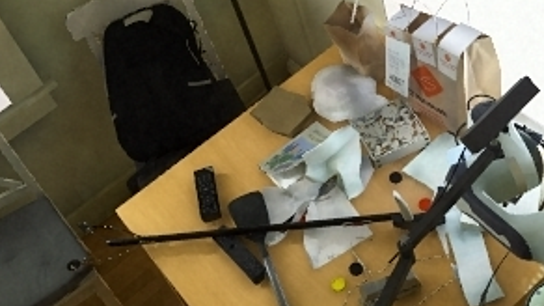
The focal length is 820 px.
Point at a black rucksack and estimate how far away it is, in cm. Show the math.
Location: (151, 68)
Opposite edges: (126, 17), (180, 150)
Span in the image = sqrt((180 - 126)**2 + (150 - 17)**2) = 144 px
Real span ~ 45.6 cm
Distance from the camera = focal length * real span / span in the image = 820 * 45.6 / 144 = 259.7 cm
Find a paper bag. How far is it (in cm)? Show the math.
Location: (433, 73)
Opposite edges: (386, 69), (501, 69)
Span in the image = 501 - 386 = 115 px
Real span ~ 28.6 cm
Distance from the camera = focal length * real span / span in the image = 820 * 28.6 / 115 = 203.9 cm
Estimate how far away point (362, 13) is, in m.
2.19
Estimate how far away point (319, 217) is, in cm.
201.1
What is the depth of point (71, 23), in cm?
260.0
